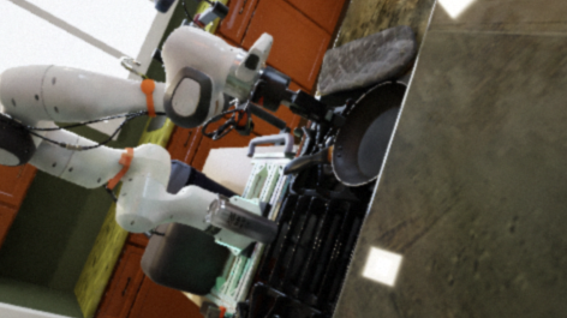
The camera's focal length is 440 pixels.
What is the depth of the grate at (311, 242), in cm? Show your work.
Actual span ≈ 21.1 cm
Edges: (294, 296), (326, 199)
Span in the image = √((326 − 294)² + (296 − 199)²) = 102 px
Distance = focal length × actual span / span in the image = 440 × 21.1 / 102 = 91.0 cm
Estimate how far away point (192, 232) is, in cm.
134.4
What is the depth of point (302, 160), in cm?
90.1
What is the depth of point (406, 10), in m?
1.005
